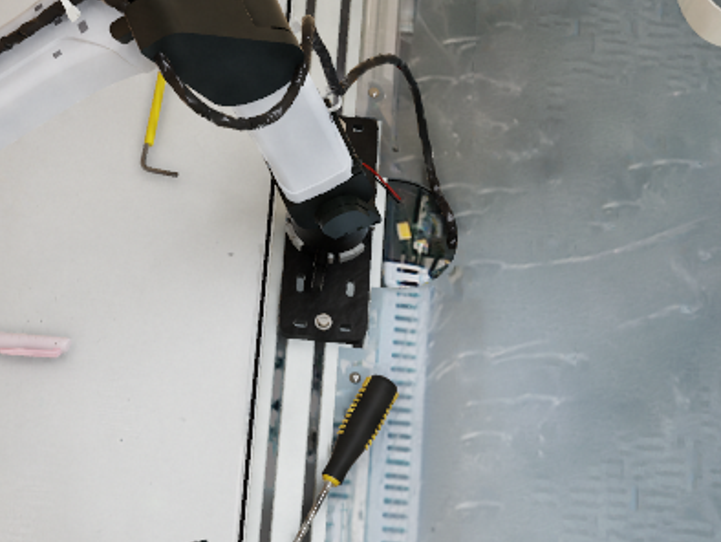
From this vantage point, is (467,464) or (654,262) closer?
(467,464)

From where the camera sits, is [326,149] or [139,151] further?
[139,151]

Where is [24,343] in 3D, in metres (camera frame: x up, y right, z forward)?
(-0.055, -0.256, 1.270)

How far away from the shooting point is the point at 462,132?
1400mm

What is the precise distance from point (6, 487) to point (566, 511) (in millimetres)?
422

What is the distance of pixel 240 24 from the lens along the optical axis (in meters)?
0.946

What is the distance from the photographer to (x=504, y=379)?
1313 mm

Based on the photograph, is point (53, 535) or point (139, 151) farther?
point (139, 151)

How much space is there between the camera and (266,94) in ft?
3.315

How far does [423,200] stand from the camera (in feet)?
4.516

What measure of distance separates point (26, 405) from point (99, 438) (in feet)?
0.202

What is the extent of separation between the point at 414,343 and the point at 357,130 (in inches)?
7.69

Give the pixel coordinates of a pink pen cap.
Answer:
(32, 346)

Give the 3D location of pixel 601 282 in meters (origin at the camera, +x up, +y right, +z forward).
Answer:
(-0.010, 0.195, 1.357)

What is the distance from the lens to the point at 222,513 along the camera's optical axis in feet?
4.092

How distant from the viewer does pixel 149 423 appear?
126.9 cm

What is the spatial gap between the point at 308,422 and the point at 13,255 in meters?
0.268

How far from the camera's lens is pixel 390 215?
1.367 metres
